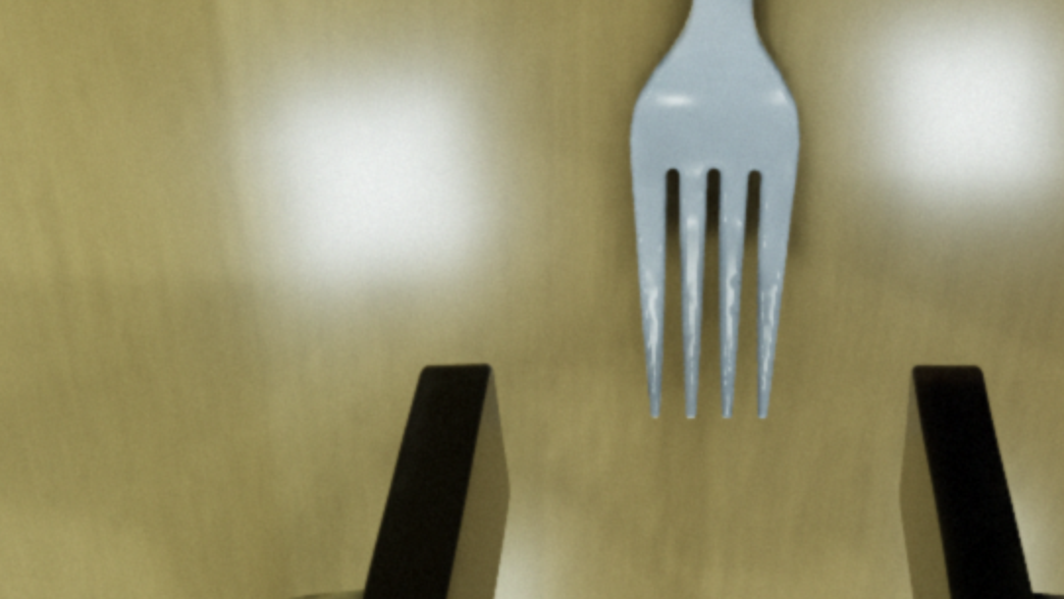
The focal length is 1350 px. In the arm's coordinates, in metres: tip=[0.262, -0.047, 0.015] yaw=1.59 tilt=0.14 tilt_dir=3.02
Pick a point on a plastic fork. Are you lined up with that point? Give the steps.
Plastic fork: at (723, 108)
Spot straight below the gripper: (699, 123)
Error right in the picture ≈ 0.003 m
Error up in the picture ≈ 0.002 m
Picture right, in the arm's axes = (cos(yaw), sin(yaw)) = (cos(1.59), sin(1.59)) = (-0.019, 1.000)
Picture up, in the arm's axes = (-sin(yaw), cos(yaw)) = (-1.000, -0.019)
Move = error right × picture right + error up × picture up = 0.003 × (-0.019, 1.000) + 0.002 × (-1.000, -0.019) = (-0.002, 0.003) m
New position = tip + move = (0.262, -0.047) + (-0.002, 0.003) = (0.260, -0.044) m
Distance to move = √((-0.002)² + 0.003²) = 0.004 m
Lined up (within 0.02 m)? 0.004 < 0.02, so yes
